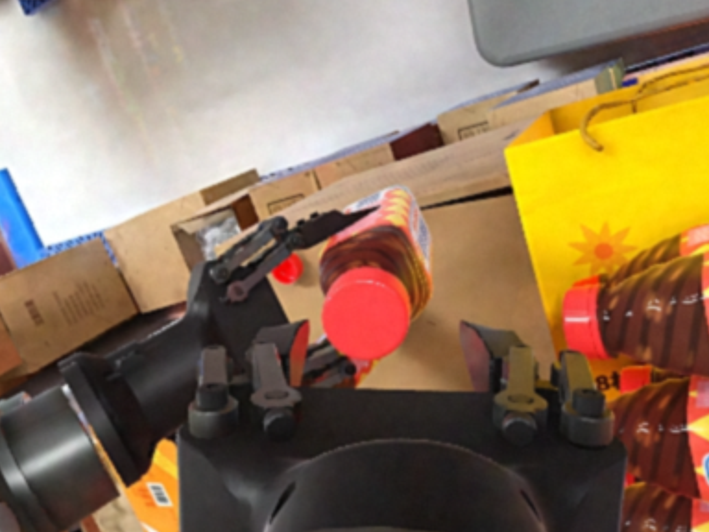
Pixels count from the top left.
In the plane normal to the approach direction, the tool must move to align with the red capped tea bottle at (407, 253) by 1 cm right and 2 cm up.
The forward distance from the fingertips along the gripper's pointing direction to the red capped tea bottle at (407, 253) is 7 cm.
